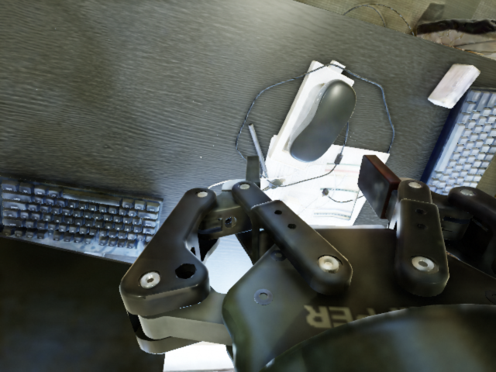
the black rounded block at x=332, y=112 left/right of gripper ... Right
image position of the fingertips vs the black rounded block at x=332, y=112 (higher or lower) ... Lower
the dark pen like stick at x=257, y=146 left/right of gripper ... Left
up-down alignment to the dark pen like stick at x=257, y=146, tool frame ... Down by 13.0 cm
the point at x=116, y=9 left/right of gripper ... Left
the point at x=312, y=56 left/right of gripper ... Right
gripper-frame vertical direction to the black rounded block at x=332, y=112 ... Down
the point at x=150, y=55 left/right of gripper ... Left
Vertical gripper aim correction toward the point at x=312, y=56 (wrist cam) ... Up
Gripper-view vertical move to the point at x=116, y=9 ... Up
